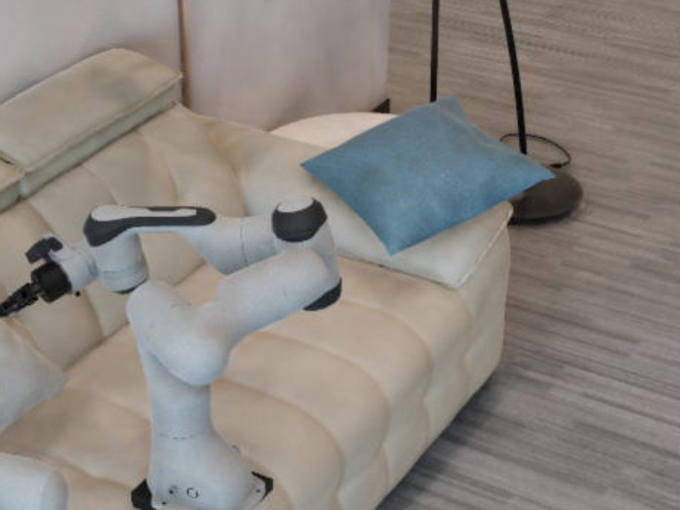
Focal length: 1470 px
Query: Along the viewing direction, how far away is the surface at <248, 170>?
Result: 367cm
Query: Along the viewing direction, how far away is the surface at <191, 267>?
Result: 347cm
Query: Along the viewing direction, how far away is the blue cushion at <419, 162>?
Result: 338cm
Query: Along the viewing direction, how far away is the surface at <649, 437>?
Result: 359cm
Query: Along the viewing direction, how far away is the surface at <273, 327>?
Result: 325cm
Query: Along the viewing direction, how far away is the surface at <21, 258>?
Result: 306cm
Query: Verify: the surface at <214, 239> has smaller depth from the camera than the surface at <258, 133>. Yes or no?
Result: Yes
